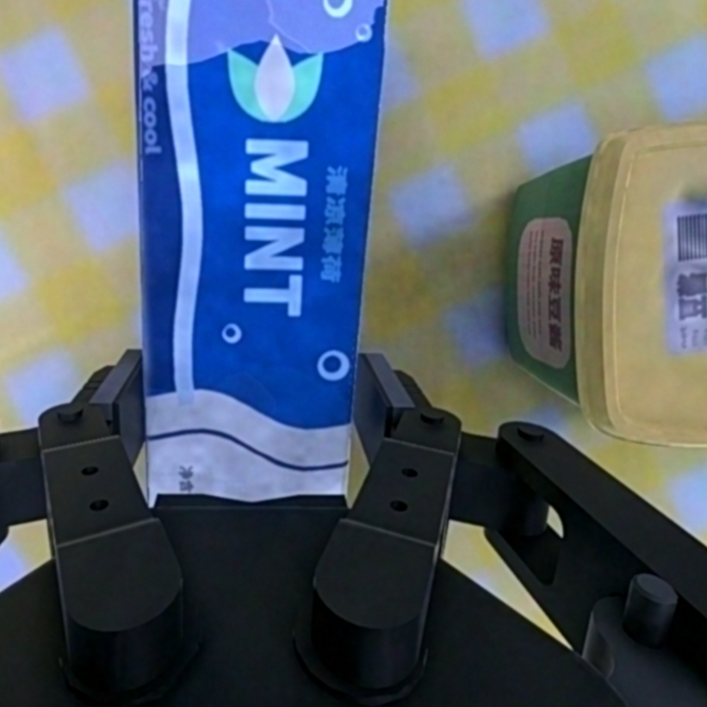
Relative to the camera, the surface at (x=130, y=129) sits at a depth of 18 centimeters.
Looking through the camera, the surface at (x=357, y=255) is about 13 centimeters away.
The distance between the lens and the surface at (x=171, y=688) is 6 centimeters.
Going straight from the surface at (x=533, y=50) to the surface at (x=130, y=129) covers 15 centimeters.
